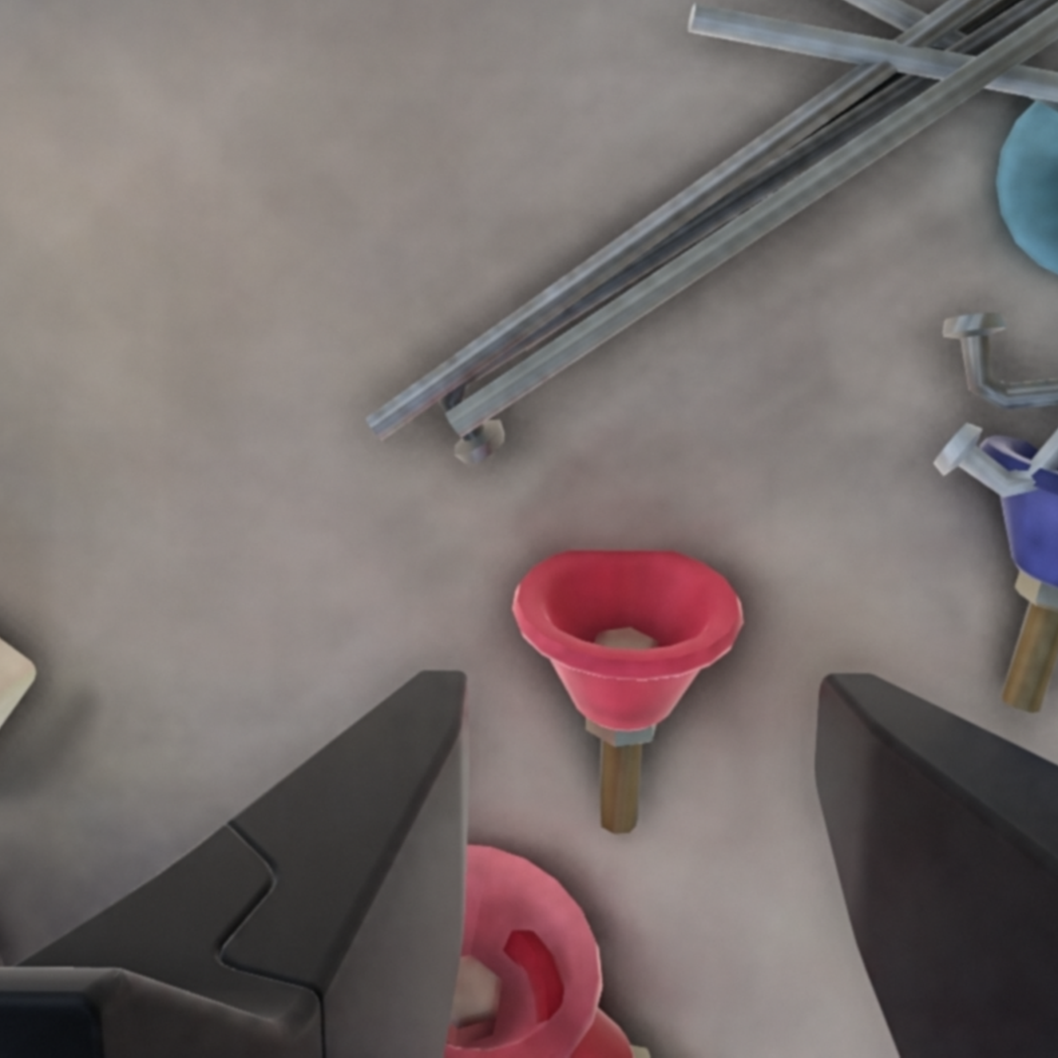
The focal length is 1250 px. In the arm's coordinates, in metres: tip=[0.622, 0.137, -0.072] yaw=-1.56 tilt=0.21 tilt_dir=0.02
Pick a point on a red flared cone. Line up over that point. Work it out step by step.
Red flared cone: pixel (593, 619)
Where the gripper would land: (625, 688)
Gap right in the image ≈ -0.002 m
Gap up in the image ≈ 0.004 m
Image right, in the arm's axes = (cos(yaw), sin(yaw)) = (cos(-1.56), sin(-1.56)) = (0.011, -1.000)
Image up, in the arm's axes = (-sin(yaw), cos(yaw)) = (1.000, 0.011)
Move = gap right · image right + gap up · image up = -0.002 · (0.011, -1.000) + 0.004 · (1.000, 0.011) = (0.004, 0.002) m
New position = tip + move = (0.622, 0.137) + (0.004, 0.002) = (0.626, 0.139) m
Length of the move = √(0.004² + 0.002²) = 0.004 m
Lined up before moving (within 0.02 m)? 0.004 < 0.02, so yes
